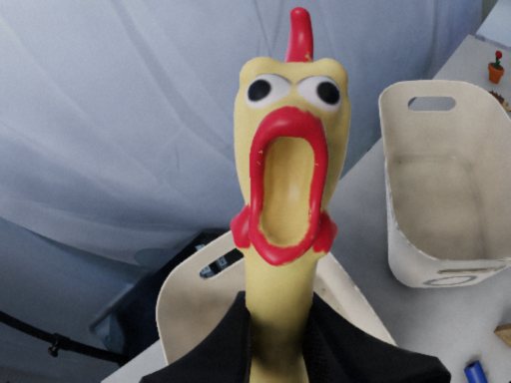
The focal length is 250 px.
| fingertip distance (the blue cylinder) (centimetres) | 29.1 |
